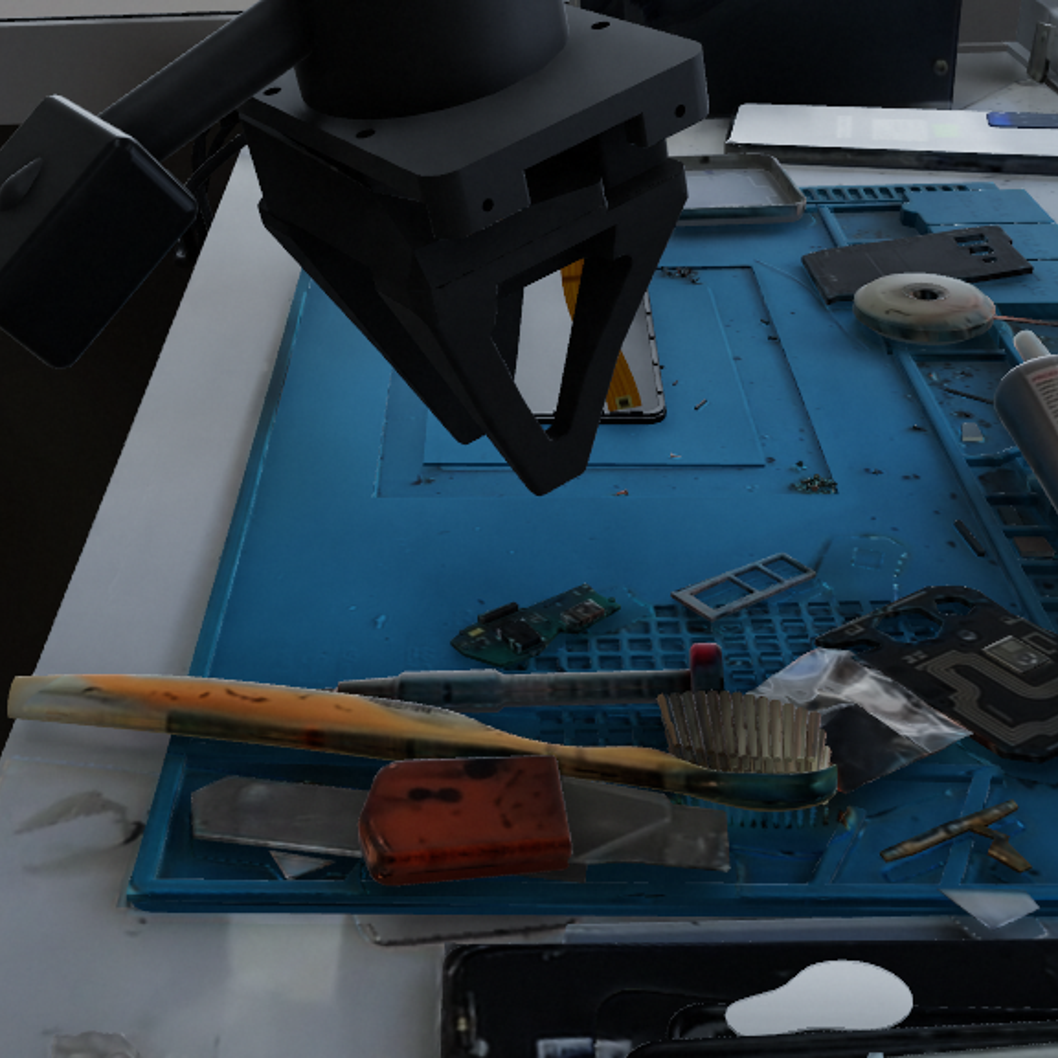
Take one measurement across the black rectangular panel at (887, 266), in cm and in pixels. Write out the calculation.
Real size ≈ 7.8 cm
Opposite edges: (812, 278), (1015, 248)
Size in pixels = √((1015 − 812)² + (278 − 248)²) = 205 px
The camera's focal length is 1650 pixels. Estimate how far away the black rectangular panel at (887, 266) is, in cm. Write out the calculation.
Distance from the camera = focal length × real size / size in pixels = 1650 × 7.8 / 205 = 62.8 cm
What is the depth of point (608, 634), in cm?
43.1
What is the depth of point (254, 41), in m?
0.314
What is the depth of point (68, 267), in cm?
29.8
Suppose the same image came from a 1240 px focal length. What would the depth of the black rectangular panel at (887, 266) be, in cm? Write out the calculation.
Distance from the camera = focal length × real size / size in pixels = 1240 × 7.8 / 205 = 47.2 cm
